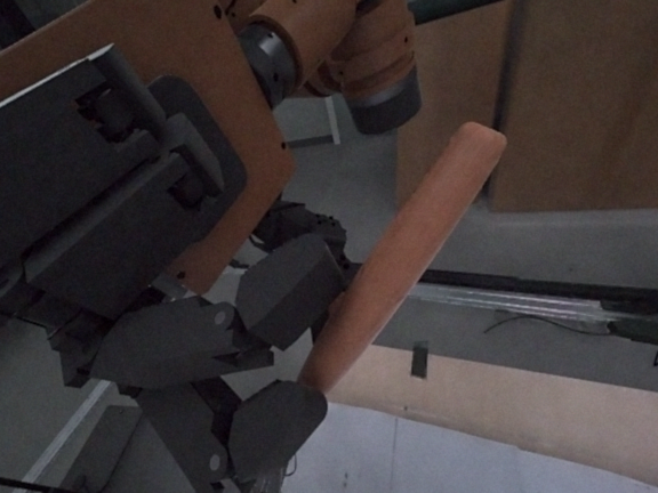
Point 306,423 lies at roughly 3.5 inches from the camera.
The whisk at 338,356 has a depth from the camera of 3.7 inches.
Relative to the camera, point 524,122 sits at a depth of 47.2 inches.
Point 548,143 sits 48.4 inches from the camera.
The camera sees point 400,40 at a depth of 9.5 inches.
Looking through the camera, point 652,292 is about 39.8 inches away.
